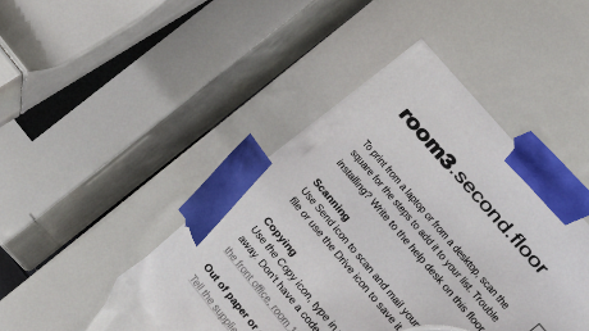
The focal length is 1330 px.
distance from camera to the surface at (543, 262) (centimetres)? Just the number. 73.5
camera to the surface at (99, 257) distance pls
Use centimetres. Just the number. 73.7
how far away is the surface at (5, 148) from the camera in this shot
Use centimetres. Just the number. 73.5
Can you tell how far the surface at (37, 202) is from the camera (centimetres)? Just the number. 72.7
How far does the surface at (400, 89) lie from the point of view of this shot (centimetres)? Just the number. 75.9
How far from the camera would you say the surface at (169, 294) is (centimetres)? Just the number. 73.0
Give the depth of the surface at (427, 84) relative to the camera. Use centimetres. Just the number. 75.9
